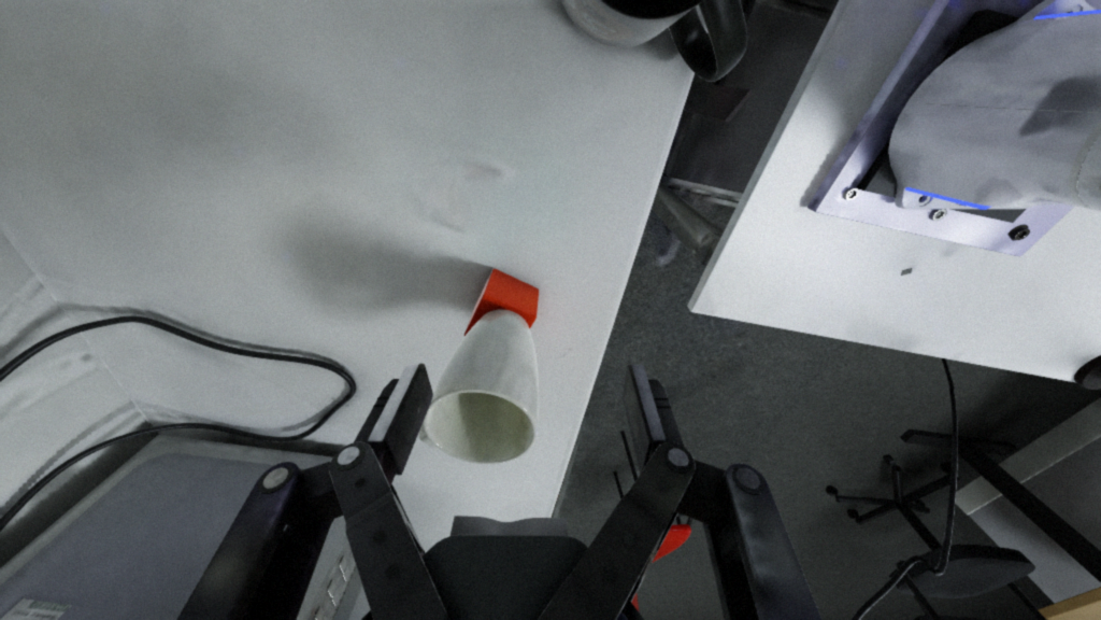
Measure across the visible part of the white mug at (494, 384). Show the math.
Actual span ≈ 11.1 cm
Edge pixels: (468, 461), (519, 315)
Span in pixels = √((519 - 468)² + (461 - 315)²) = 155 px
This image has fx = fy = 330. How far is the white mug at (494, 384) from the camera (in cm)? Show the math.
Distance = focal length × actual span / span in pixels = 330 × 11.1 / 155 = 23.6 cm
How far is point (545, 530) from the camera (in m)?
0.088
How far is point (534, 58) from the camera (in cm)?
22.7
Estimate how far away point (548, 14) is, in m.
0.215
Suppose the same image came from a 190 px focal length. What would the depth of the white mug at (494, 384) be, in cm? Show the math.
Distance = focal length × actual span / span in pixels = 190 × 11.1 / 155 = 13.6 cm
